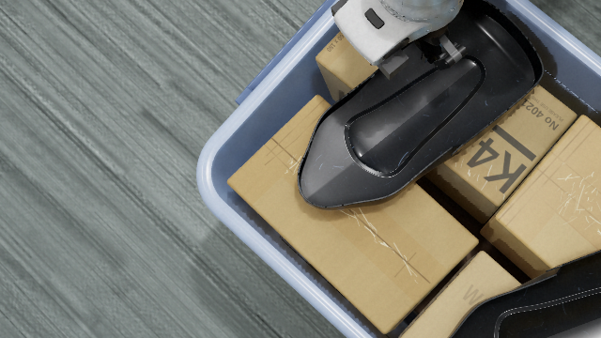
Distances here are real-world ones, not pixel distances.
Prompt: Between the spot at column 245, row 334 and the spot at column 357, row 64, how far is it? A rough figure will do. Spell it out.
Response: sixty-six centimetres

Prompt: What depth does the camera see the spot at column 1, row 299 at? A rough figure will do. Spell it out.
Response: one hundred sixty-three centimetres

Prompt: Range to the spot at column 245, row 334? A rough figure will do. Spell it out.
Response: one hundred fifty-eight centimetres

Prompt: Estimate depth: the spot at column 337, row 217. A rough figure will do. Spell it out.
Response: one hundred six centimetres

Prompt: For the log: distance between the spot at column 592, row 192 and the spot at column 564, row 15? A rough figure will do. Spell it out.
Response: sixty-six centimetres

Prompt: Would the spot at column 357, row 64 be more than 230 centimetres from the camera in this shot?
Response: no

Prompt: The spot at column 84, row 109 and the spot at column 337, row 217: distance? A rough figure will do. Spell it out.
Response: seventy-eight centimetres

